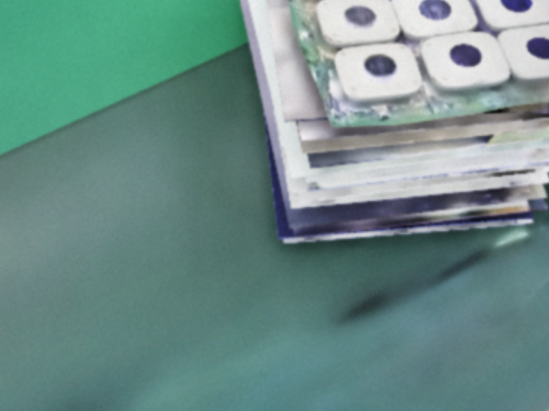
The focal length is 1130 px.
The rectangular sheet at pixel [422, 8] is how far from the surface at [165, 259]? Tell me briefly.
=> 0.22 m or so.
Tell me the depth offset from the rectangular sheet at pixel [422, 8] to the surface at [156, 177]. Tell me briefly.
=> 0.11 m more distance.
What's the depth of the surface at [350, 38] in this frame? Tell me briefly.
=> Roughly 0.62 m.
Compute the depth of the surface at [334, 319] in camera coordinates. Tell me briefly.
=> The camera is 0.69 m from the surface at [334, 319].
